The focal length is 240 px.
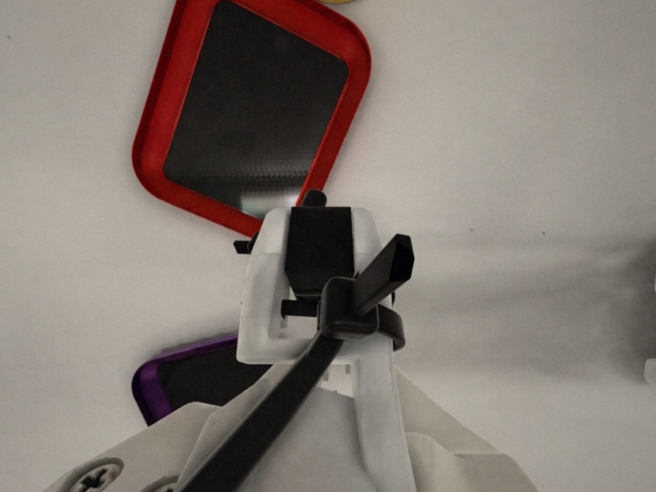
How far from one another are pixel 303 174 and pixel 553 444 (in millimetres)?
245

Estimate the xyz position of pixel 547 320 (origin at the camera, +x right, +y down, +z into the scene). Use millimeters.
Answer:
(136, 46, 145)

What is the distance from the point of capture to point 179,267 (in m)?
0.132

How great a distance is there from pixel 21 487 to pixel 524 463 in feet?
1.096

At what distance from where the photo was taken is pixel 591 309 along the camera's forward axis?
0.144m

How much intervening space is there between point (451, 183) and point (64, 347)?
0.782 feet

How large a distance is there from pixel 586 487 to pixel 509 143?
0.250m

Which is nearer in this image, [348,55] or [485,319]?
[348,55]

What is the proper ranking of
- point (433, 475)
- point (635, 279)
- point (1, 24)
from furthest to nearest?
point (635, 279)
point (1, 24)
point (433, 475)

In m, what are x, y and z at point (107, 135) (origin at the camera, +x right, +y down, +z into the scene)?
(-0.110, -0.055, 0.121)

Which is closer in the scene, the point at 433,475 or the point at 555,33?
the point at 433,475

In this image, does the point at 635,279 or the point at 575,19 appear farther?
the point at 635,279

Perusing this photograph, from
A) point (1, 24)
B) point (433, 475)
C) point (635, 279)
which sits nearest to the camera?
point (433, 475)

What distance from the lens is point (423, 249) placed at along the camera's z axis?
135 millimetres

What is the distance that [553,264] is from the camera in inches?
5.47

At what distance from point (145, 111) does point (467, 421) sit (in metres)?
0.254

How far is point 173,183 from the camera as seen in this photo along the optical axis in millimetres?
124

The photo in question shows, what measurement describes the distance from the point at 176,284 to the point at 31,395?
0.113m

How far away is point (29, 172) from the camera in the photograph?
0.123 m

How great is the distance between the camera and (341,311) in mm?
24

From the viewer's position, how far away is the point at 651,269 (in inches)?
5.57

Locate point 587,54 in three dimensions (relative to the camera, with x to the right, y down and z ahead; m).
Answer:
(0.132, -0.098, 0.122)

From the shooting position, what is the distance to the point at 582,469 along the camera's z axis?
16.4 centimetres
